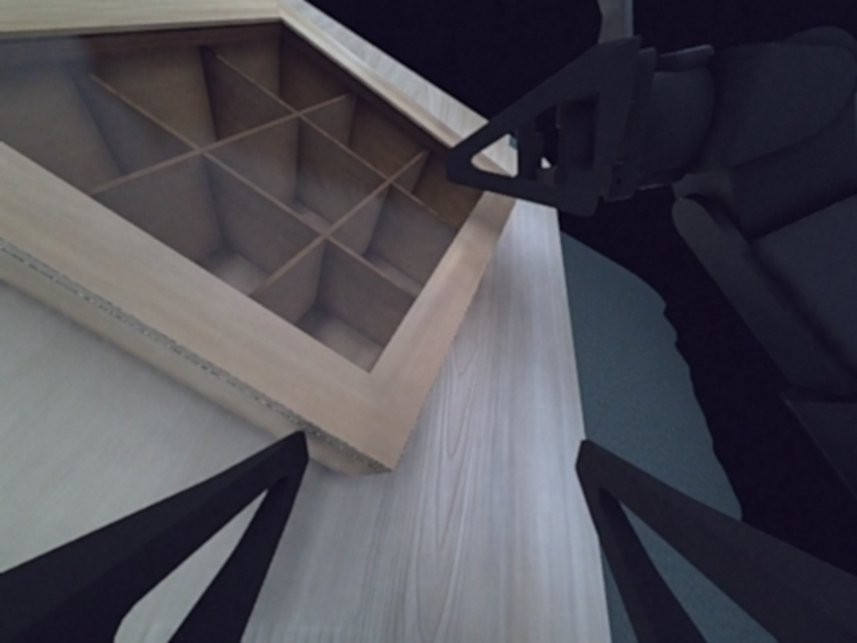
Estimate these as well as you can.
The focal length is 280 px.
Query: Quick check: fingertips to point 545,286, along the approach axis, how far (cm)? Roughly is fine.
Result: 25 cm
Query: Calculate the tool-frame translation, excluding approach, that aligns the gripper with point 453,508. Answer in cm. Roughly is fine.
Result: 1 cm right; 9 cm down
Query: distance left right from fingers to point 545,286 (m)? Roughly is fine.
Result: 0.13 m right
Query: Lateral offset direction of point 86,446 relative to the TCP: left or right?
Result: left
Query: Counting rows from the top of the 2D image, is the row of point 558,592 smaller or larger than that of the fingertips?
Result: larger
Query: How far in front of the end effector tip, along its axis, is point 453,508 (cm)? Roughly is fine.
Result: 4 cm
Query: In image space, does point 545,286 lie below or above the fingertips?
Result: above
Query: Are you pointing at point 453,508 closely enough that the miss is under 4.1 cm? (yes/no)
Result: no
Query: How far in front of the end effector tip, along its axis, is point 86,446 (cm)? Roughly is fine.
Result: 1 cm
